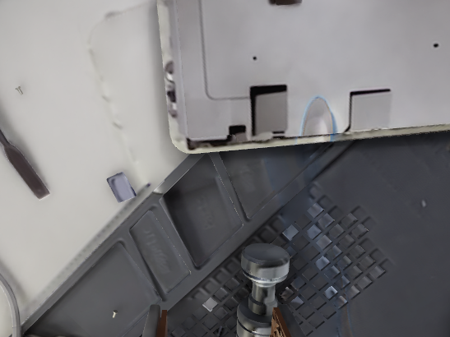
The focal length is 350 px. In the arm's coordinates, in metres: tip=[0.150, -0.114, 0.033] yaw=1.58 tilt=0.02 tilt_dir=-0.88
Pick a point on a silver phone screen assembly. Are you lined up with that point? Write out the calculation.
Silver phone screen assembly: pixel (382, 77)
Going straight down, the gripper lands at: (211, 275)
Error right in the picture: about 0.073 m
Error up in the picture: about 0.101 m
Picture right, in the arm's axes = (cos(yaw), sin(yaw)) = (cos(1.58), sin(1.58)) = (-0.009, 1.000)
Picture up, in the arm's axes = (-sin(yaw), cos(yaw)) = (-1.000, -0.009)
Move = error right * picture right + error up * picture up = 0.073 * (-0.009, 1.000) + 0.101 * (-1.000, -0.009) = (-0.102, 0.072) m
Goal = tip + move = (0.150, -0.114) + (-0.102, 0.072) = (0.048, -0.042) m
Length of the move = sqrt((-0.102)^2 + 0.072^2) = 0.125 m
Lined up (within 0.02 m)? 0.125 >= 0.02, so no
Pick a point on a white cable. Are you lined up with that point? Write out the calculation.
White cable: pixel (14, 320)
Going straight down, the gripper lands at: (211, 275)
Error right in the picture: about -0.104 m
Error up in the picture: about -0.023 m
Picture right, in the arm's axes = (cos(yaw), sin(yaw)) = (cos(1.58), sin(1.58)) = (-0.009, 1.000)
Picture up, in the arm's axes = (-sin(yaw), cos(yaw)) = (-1.000, -0.009)
Move = error right * picture right + error up * picture up = -0.104 * (-0.009, 1.000) + (-0.023) * (-1.000, -0.009) = (0.024, -0.104) m
Goal = tip + move = (0.150, -0.114) + (0.024, -0.104) = (0.174, -0.218) m
Length of the move = sqrt(0.024^2 + (-0.104)^2) = 0.107 m
Lined up (within 0.02 m)? 0.107 >= 0.02, so no
